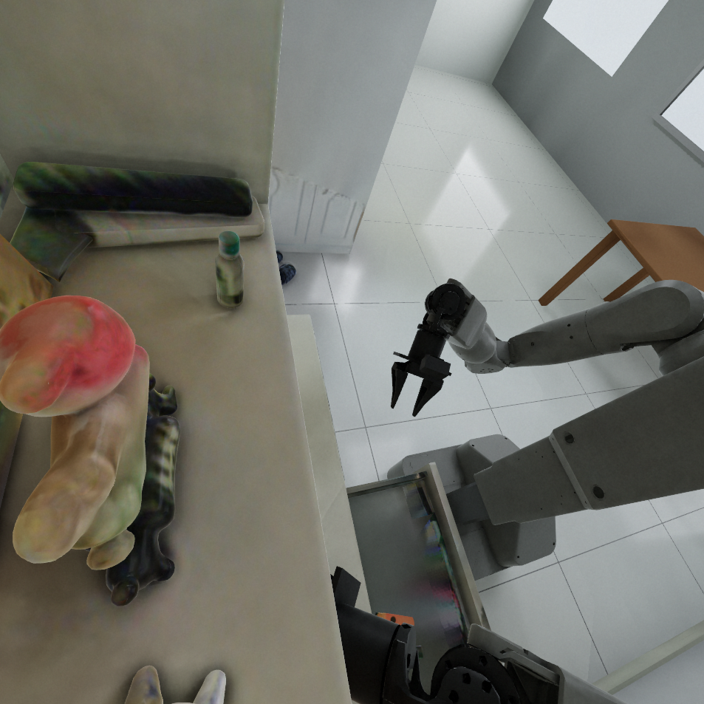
farther target (the lumpy ornament at (119, 459), the small bottle at (227, 290)): The small bottle
closest to lens, the small dark pouch at (49, 259) or the long off-white bar at (170, 225): The small dark pouch
the long dark cylinder at (168, 200) depth estimate: 27.9 centimeters
estimated depth of point (174, 605): 18.4 centimeters
distance the long dark cylinder at (168, 200) to the small dark pouch at (49, 259): 8.9 centimeters
est. distance the small bottle at (227, 290) to the long off-white bar at (170, 225): 8.1 centimeters
